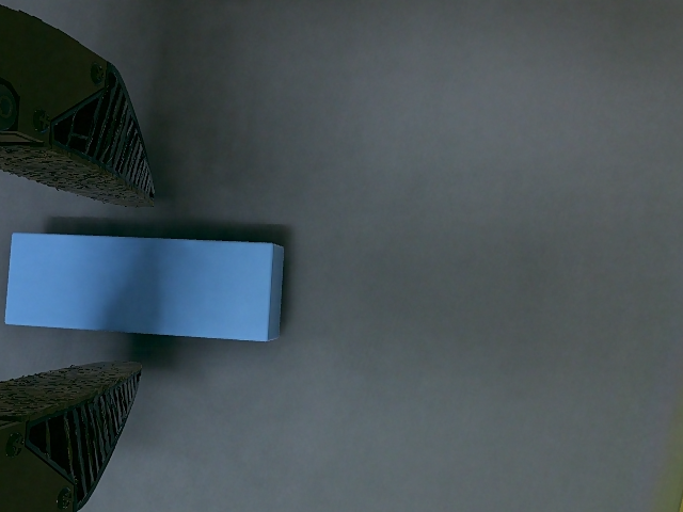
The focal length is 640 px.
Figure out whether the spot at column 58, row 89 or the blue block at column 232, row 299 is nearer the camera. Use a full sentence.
Comparing the blue block at column 232, row 299 with the spot at column 58, row 89, the nearer to the camera is the spot at column 58, row 89.

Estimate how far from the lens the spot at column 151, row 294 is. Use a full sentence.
Relative to the camera, the spot at column 151, row 294 sits at a depth of 7.4 inches.

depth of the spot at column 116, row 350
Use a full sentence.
From the lens, the spot at column 116, row 350 is about 8.0 inches away.

